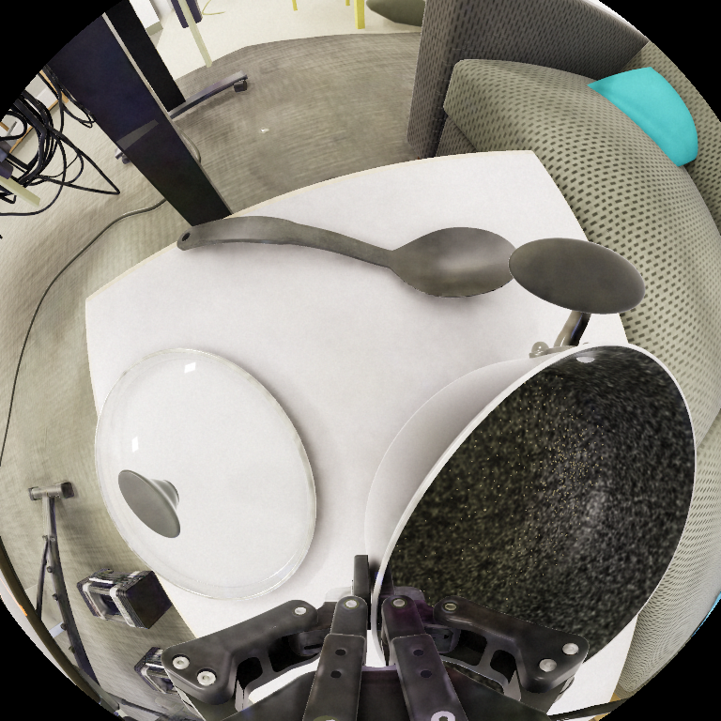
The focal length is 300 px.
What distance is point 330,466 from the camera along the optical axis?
21.9 cm

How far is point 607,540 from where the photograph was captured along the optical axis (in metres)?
0.16

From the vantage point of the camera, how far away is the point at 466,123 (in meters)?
0.41

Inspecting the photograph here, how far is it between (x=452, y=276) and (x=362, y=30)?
1.75 m

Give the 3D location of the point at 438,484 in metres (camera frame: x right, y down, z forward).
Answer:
(0.057, 0.091, 0.200)

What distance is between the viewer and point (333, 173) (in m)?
0.73

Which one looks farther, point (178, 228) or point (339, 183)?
point (178, 228)

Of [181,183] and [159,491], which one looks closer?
[159,491]

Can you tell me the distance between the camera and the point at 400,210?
24.1cm

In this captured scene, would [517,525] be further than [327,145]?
No

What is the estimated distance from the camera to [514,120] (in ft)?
0.99

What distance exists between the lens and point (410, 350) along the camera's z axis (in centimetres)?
22.7

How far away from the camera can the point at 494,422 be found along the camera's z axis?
0.674ft

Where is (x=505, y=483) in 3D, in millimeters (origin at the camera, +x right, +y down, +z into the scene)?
(114, 96, 201)

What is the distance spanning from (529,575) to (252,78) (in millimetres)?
1651

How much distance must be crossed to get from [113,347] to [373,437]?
10.72 inches

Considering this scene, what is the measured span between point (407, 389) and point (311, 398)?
74mm
